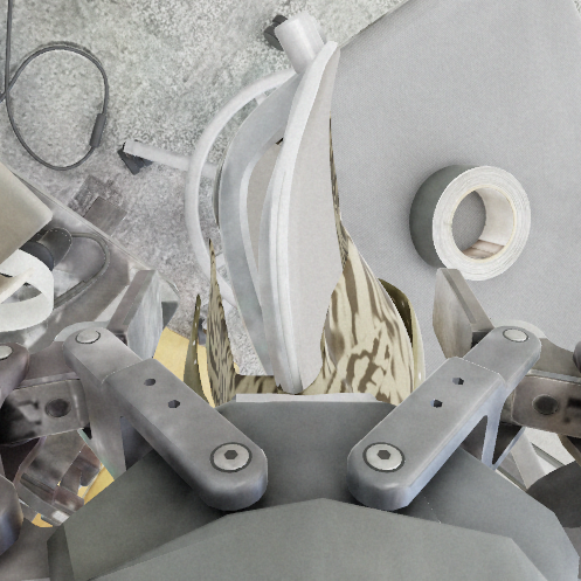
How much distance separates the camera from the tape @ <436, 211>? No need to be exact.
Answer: 61 centimeters
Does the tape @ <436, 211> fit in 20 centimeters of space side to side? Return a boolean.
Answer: True
